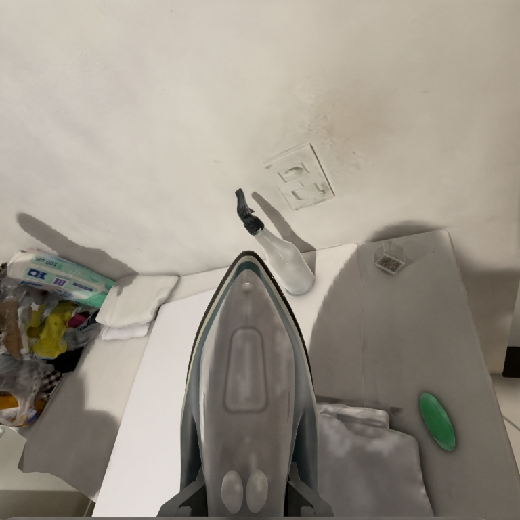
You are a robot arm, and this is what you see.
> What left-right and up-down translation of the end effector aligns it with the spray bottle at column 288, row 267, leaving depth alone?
Right 6.0 centimeters and up 15.1 centimeters
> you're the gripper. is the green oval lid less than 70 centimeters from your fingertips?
Yes
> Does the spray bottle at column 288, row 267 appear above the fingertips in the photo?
Yes
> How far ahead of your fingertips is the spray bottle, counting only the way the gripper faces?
Roughly 32.2 centimeters
